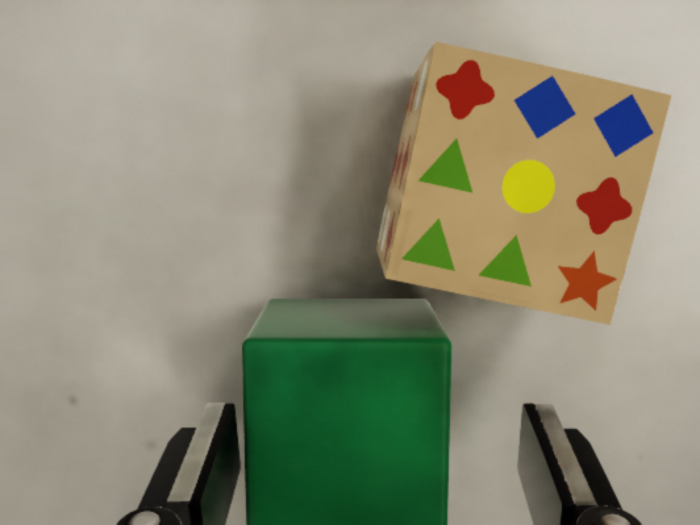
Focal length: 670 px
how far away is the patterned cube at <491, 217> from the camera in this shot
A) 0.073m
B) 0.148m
B) 0.148m
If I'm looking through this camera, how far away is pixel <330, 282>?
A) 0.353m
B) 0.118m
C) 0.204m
C) 0.204m
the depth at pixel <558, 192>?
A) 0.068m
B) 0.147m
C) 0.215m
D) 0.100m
B) 0.147m
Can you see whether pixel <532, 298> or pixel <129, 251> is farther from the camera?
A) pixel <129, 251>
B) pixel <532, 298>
A) pixel <129, 251>
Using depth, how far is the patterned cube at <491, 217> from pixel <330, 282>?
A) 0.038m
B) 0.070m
B) 0.070m
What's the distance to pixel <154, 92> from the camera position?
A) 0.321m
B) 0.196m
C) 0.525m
B) 0.196m
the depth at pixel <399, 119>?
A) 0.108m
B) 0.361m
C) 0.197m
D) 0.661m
C) 0.197m
